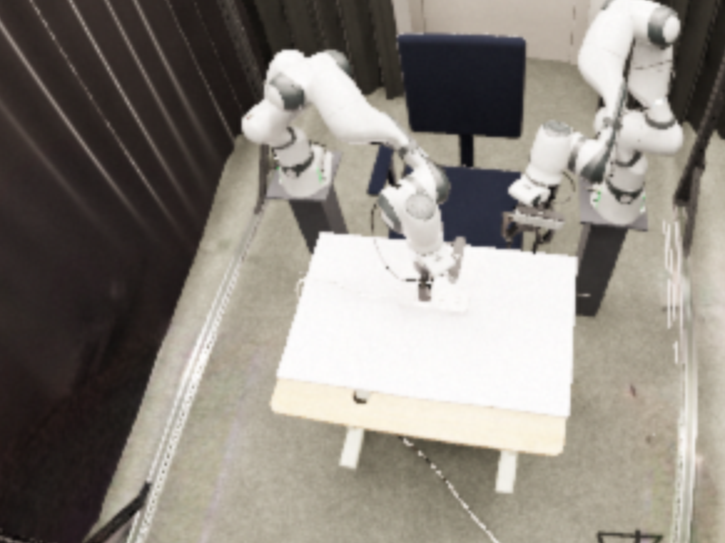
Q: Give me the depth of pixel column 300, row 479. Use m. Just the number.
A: 2.01
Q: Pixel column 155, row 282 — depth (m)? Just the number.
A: 2.36
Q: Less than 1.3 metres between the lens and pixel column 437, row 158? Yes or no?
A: no
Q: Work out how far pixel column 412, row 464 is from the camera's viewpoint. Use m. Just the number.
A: 1.98
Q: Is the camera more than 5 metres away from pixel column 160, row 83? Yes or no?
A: no
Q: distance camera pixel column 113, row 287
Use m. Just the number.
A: 2.08
